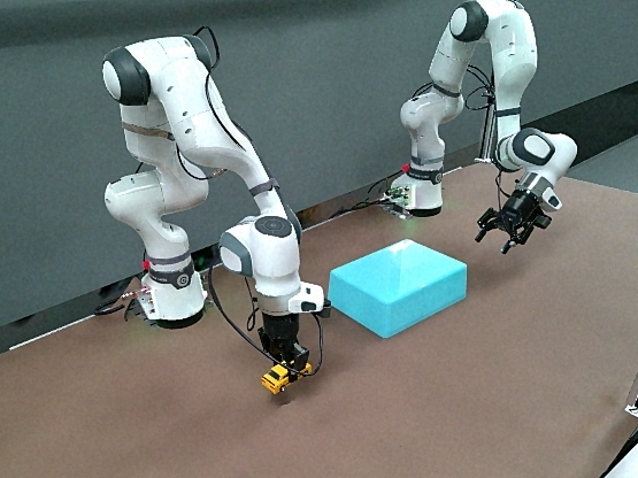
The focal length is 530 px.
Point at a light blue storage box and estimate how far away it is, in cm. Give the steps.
Location: (413, 286)
Edge pixels: (342, 311), (459, 261)
Size in pixels = sqrt((459 - 342)^2 + (311 - 261)^2) = 127 px
Physical size: about 34.8 cm
Distance from the camera = focal length * physical size / size in pixels = 530 * 34.8 / 127 = 145.2 cm
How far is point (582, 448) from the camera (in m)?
1.012
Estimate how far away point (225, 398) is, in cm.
121.1
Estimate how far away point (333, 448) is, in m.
1.062
